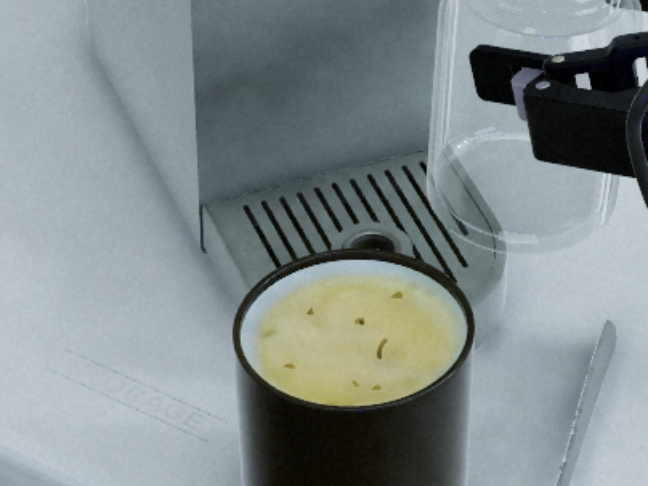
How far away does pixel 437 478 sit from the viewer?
1.211 m

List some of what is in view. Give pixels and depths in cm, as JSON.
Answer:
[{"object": "silver fork", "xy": [570, 457], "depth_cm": 127.4}, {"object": "coffee maker drip tray", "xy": [241, 281], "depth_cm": 133.4}, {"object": "drip tray grate", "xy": [401, 167], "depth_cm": 138.4}, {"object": "dark brown tapered cup", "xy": [377, 352], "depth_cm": 119.8}]

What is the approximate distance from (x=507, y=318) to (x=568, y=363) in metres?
0.036

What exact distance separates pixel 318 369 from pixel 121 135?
0.918 feet

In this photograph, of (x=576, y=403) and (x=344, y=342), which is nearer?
(x=344, y=342)

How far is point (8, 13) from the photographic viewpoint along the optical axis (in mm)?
1514

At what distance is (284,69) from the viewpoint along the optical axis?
1339mm

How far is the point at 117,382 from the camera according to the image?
4.359ft

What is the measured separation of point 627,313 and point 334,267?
0.169 meters

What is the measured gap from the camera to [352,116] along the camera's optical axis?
53.87 inches

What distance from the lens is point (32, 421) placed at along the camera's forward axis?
131.3cm

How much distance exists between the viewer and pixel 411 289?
1.227 metres

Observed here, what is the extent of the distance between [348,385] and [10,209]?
0.271 meters

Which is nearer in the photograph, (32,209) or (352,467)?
(352,467)

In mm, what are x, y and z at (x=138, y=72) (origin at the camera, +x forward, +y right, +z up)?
(1411, -79, 72)

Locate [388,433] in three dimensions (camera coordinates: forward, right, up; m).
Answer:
(1.180, 0.023, -0.068)

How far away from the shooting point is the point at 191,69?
1322 mm
